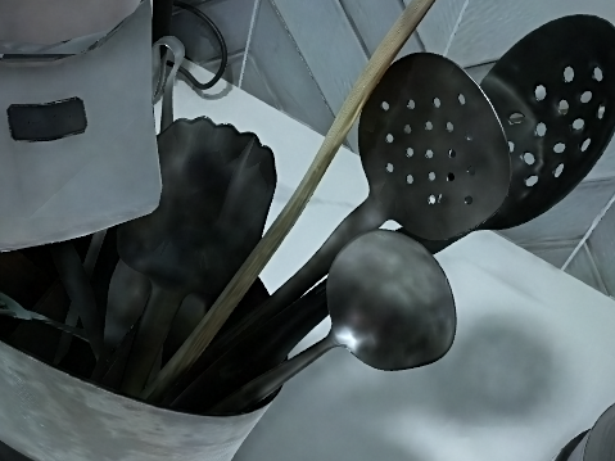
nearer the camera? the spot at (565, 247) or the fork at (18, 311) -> The fork at (18, 311)
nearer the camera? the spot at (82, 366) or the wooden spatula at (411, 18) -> The wooden spatula at (411, 18)
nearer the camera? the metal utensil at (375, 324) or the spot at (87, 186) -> The spot at (87, 186)
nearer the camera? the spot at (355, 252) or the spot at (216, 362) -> The spot at (355, 252)
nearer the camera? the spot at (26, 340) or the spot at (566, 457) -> The spot at (26, 340)
